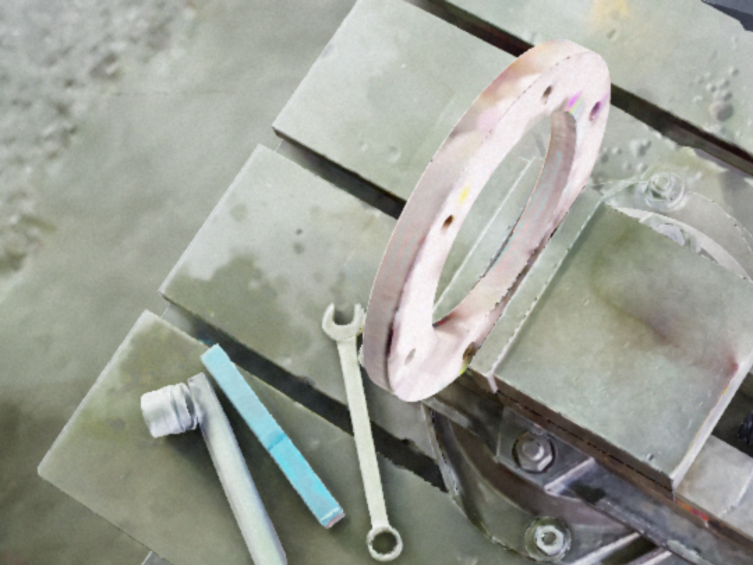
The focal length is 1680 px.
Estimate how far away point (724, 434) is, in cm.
126.3
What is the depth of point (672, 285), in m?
1.198
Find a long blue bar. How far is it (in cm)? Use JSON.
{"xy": [234, 384], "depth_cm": 138.0}
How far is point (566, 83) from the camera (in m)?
1.093
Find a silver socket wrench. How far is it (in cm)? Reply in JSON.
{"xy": [215, 424], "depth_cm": 137.5}
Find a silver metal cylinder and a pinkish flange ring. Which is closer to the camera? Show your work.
Silver metal cylinder: at (169, 401), depth ≈ 137.1 cm
Pinkish flange ring: at (435, 221), depth ≈ 102.0 cm
Comparison: 102.0 < 137.1
Closer to the camera: pinkish flange ring
